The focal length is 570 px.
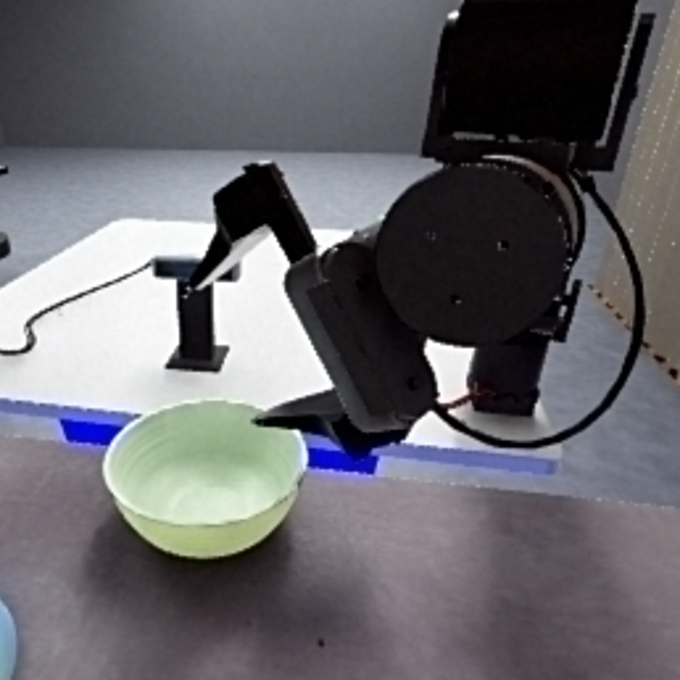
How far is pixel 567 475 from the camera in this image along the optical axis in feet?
5.629

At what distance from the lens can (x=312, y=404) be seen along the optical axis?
347mm

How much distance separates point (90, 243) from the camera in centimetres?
97.5

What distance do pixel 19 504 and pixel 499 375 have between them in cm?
41.0

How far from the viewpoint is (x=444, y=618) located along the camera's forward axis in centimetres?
34.6

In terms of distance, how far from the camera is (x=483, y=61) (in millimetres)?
237

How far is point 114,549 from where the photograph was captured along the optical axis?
36.0 centimetres

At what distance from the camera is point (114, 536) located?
1.215ft

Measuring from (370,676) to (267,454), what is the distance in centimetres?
16.6

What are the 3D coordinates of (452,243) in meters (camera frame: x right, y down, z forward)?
(0.033, -0.031, 0.203)

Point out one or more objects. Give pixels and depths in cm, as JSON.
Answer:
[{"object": "green bowl", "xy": [204, 454], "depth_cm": 43.2}]

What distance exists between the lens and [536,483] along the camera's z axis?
1.671 m

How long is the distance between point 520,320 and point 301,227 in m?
0.144

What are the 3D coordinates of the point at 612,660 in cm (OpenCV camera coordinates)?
(14.0, 17.7, 33.6)
